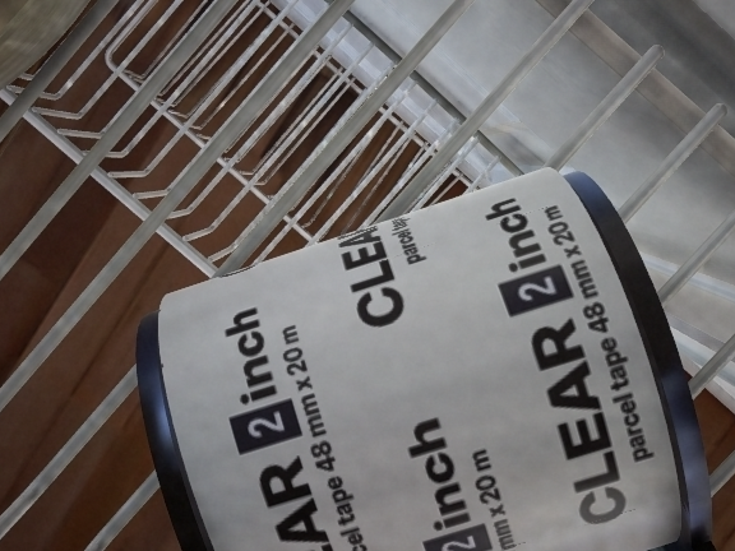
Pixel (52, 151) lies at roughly 36.2 inches from the camera.
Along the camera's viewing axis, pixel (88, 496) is 37.5 inches out.
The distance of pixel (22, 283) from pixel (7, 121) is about 32.3 inches.
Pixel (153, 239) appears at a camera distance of 36.5 inches.
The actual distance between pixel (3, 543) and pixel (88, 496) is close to 3.6 inches.
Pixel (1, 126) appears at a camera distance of 6.0 inches.
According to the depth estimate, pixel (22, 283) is 36.7 inches from the camera.
